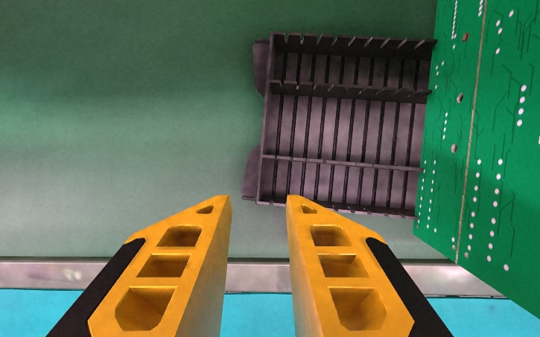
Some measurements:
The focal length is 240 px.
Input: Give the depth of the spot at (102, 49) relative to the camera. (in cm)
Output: Approximately 24 cm
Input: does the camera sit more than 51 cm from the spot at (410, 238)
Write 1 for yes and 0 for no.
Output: 0
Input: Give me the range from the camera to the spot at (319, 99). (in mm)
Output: Approximately 217 mm
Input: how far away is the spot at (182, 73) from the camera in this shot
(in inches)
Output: Approximately 9 in
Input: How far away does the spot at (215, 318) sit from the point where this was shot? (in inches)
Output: Approximately 3 in
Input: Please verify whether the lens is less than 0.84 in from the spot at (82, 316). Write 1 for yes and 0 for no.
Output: 0
